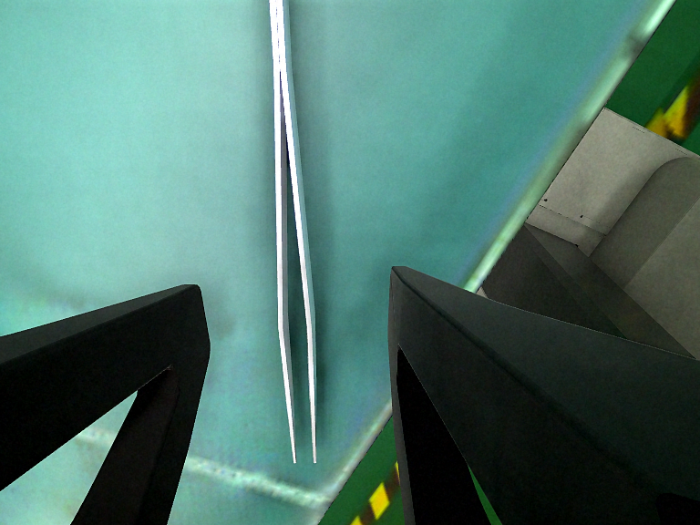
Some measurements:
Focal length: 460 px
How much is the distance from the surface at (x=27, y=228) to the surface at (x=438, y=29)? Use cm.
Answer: 8.8 centimeters
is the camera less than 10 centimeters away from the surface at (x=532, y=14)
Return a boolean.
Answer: True
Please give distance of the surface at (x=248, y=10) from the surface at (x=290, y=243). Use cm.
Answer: 4.3 centimeters
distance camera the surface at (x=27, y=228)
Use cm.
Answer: 9.3 centimeters
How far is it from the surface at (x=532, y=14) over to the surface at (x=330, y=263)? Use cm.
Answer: 5.8 centimeters
